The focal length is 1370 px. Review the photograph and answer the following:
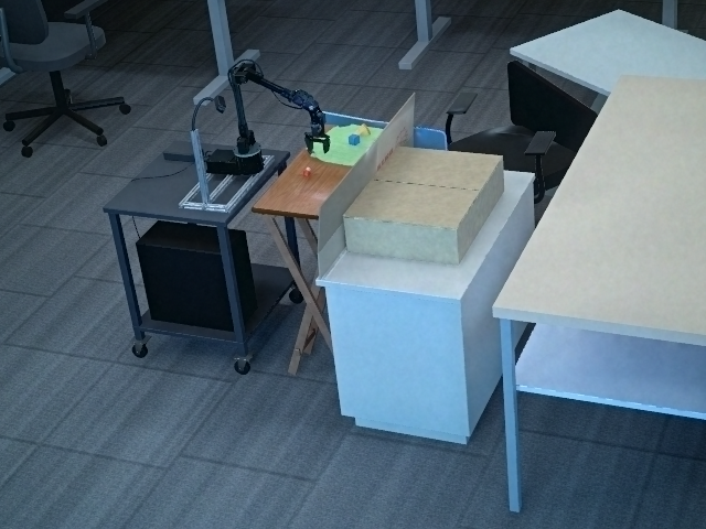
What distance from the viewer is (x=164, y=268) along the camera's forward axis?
486.2cm

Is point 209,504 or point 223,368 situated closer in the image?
point 209,504

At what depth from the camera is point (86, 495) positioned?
443.6 cm

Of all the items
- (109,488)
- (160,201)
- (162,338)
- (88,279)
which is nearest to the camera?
(109,488)

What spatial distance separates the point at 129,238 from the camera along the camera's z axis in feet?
19.283

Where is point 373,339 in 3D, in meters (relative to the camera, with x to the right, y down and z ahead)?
(0.065, 0.240, 4.360)

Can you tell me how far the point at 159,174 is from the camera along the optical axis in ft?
16.125

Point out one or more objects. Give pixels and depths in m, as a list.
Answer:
- shipping box [444, 187]: 4.458 m

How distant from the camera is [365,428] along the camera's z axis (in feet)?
15.071

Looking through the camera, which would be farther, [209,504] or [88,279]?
[88,279]

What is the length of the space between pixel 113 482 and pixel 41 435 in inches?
15.94

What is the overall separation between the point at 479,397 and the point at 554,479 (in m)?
0.376

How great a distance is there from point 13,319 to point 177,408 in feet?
3.253

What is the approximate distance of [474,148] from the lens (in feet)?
17.419

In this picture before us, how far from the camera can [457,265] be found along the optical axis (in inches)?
169.19

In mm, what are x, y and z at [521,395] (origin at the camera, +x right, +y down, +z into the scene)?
(572, 445, 4665)

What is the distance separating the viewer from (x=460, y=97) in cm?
530.1

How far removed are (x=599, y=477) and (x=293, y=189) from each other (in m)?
1.375
